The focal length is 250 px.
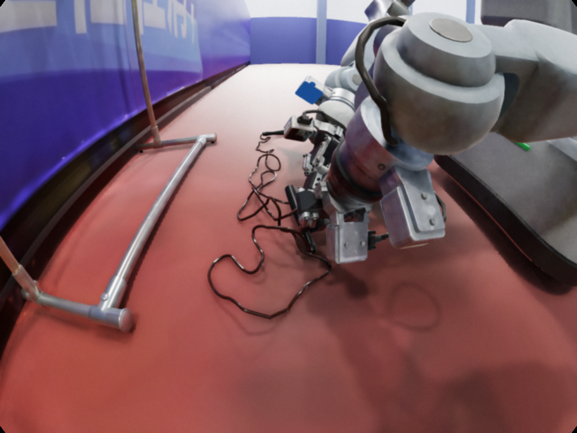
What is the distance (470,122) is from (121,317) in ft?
1.267

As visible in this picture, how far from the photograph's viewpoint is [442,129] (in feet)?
0.376

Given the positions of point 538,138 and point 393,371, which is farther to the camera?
point 393,371

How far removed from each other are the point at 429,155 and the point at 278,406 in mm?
280

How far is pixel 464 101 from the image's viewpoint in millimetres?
95

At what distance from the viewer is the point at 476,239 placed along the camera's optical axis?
399mm

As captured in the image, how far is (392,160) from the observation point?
0.535 ft

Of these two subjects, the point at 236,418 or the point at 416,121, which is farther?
the point at 236,418

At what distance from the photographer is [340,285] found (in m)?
0.335

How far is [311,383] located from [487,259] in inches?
15.38

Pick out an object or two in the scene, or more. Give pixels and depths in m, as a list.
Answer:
- dark brown jump rope (293, 233): 0.363 m
- silver tube rack (109, 310): 0.247 m

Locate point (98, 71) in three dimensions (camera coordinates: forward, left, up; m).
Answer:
(0.439, 0.509, 0.388)

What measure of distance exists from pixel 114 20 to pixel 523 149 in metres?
1.063

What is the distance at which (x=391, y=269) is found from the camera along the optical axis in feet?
1.161

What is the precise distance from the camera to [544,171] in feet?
0.796

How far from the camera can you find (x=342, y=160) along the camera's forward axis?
211mm

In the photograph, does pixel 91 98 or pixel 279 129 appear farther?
pixel 279 129

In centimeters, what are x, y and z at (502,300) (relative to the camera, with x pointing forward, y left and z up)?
(28.1, -35.5, -13.9)
